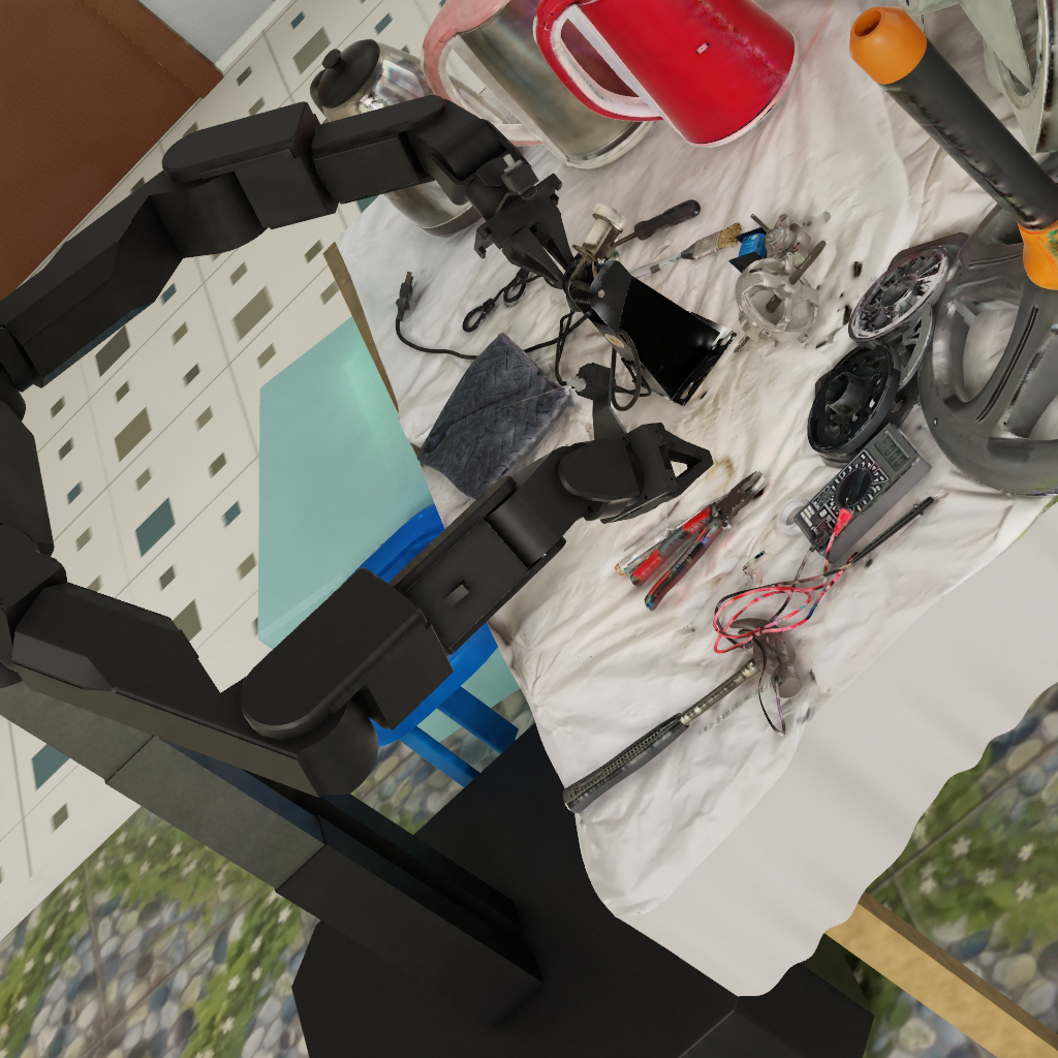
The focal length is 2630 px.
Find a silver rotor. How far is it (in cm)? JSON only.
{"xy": [764, 318], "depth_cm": 257.6}
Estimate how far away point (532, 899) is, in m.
3.091
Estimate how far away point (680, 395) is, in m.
2.706
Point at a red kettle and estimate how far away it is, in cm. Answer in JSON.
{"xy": [726, 73], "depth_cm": 284.9}
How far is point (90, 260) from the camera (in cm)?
274.1
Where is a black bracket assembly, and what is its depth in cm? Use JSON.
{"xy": [687, 348], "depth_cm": 270.4}
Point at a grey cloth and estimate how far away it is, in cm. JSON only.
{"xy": [509, 404], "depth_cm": 288.0}
